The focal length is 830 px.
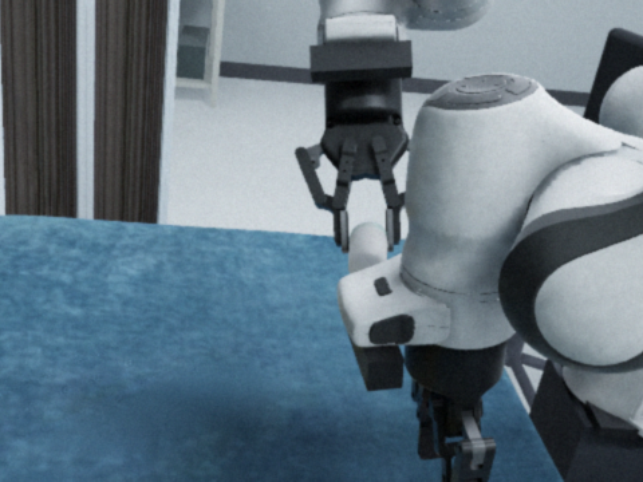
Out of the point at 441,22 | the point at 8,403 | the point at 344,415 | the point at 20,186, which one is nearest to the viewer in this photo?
the point at 441,22

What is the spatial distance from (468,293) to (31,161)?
108.8cm

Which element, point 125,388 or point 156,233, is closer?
point 125,388

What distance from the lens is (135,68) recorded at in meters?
1.961

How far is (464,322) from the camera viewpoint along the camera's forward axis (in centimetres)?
56.5

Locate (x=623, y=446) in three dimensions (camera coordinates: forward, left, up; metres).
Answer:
(0.999, -0.360, -0.245)

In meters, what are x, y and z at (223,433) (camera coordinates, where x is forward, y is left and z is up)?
(0.878, 0.105, -0.204)

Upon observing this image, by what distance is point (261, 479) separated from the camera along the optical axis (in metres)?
0.826

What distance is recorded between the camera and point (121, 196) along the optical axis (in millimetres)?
2040

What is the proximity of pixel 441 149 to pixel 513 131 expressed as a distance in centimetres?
4.4

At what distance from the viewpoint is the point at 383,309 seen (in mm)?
570

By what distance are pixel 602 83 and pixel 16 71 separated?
4.767 ft

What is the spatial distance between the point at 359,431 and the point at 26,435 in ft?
1.148

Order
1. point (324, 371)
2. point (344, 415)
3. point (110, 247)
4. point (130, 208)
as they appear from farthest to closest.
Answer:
1. point (130, 208)
2. point (110, 247)
3. point (324, 371)
4. point (344, 415)

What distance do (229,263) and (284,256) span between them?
8.8cm

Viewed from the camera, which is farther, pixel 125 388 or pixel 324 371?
pixel 324 371

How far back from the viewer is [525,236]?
0.454 m

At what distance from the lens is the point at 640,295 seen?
0.423 meters

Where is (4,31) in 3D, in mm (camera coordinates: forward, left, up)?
(1217, 469, 311)

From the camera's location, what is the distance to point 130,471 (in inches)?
31.91

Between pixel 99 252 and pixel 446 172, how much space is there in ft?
2.496

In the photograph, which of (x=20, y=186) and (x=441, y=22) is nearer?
(x=441, y=22)

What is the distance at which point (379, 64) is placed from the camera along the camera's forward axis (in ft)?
2.403
